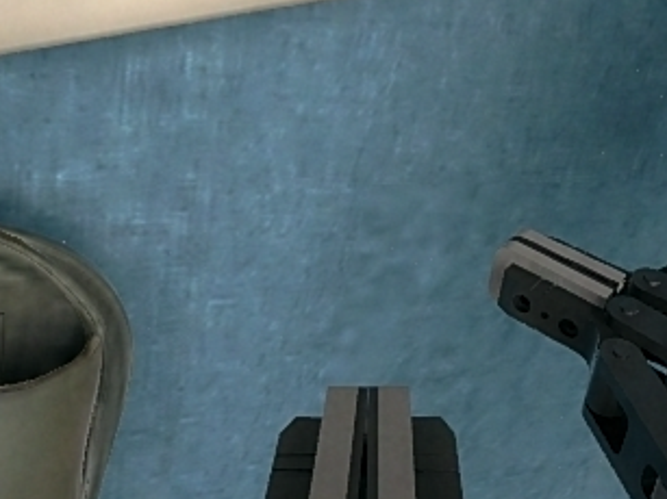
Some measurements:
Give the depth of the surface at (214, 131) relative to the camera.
~0.372 m.
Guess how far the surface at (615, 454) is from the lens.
~0.287 m.
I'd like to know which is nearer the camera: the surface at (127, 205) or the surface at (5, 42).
The surface at (5, 42).
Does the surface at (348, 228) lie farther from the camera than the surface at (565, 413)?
No.
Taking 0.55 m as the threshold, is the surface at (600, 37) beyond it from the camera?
No.
